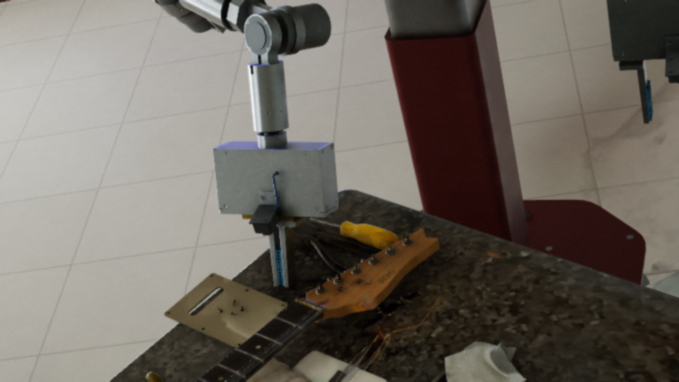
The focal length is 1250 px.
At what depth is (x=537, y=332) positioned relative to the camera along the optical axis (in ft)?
4.595

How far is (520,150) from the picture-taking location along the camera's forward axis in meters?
3.050

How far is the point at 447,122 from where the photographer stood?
6.249ft

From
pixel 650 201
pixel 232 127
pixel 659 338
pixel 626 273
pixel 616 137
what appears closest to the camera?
pixel 659 338

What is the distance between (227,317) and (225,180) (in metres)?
0.168

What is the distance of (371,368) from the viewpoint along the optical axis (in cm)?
141.1

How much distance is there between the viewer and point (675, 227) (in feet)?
8.816

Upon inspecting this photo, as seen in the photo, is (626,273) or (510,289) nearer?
(510,289)

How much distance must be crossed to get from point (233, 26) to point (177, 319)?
0.371 metres

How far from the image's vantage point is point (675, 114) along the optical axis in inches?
119.37

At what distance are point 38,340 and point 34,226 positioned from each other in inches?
18.92

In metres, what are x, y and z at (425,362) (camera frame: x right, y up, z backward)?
(0.096, -0.191, -1.400)

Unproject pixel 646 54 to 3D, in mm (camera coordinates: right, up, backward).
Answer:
(340, 151, -1386)

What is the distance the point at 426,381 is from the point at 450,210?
2.173 ft

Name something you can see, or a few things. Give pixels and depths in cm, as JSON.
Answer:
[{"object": "guitar", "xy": [319, 305], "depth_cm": 142.9}, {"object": "yellow screwdriver", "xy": [347, 229], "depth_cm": 160.7}, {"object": "beige cover plate", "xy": [240, 324], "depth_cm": 152.0}]

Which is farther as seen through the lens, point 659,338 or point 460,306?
point 460,306

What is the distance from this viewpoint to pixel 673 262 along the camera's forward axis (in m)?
2.599

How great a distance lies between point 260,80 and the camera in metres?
1.479
